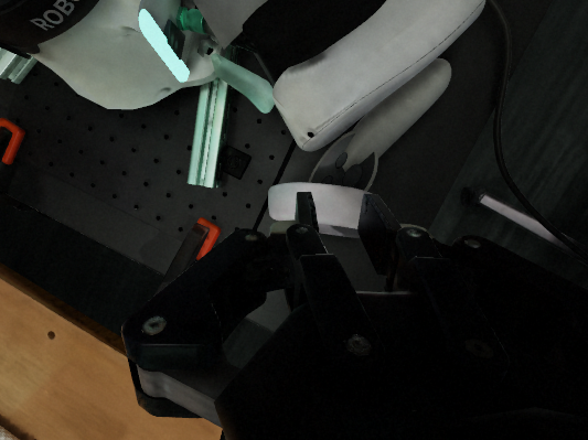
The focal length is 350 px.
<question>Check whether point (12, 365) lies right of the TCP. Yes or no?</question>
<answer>No.</answer>
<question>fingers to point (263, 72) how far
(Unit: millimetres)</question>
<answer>202 mm.</answer>
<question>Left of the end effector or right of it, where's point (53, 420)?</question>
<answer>Left.</answer>
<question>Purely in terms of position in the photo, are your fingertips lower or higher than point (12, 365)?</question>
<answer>Higher.</answer>
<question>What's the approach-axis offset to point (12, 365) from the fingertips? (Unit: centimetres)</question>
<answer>11.8 cm.</answer>
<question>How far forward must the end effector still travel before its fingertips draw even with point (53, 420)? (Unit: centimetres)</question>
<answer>8.9 cm.</answer>
